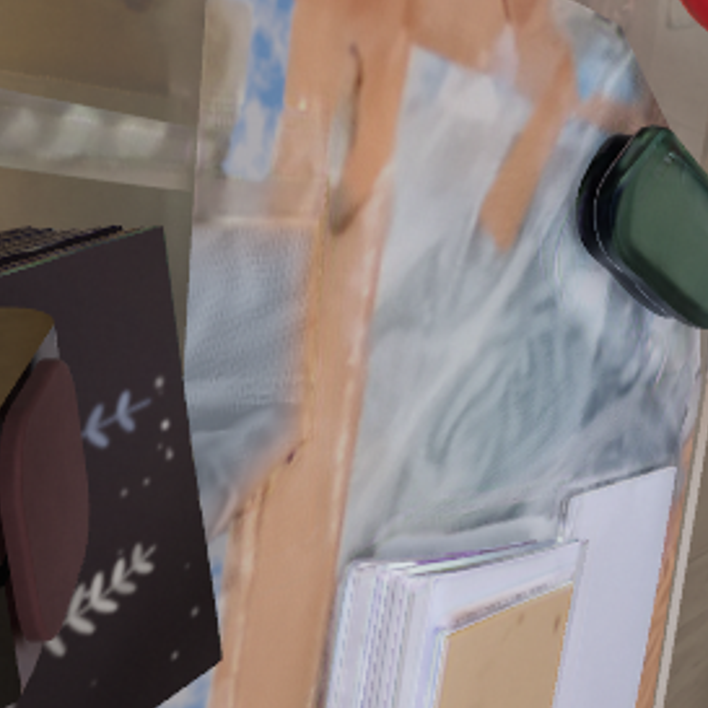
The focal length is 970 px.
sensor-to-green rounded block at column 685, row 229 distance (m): 0.55
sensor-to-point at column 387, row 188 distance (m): 0.39
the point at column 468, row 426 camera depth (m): 0.47
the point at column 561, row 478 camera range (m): 0.56
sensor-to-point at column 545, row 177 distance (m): 0.48
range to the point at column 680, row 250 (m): 0.55
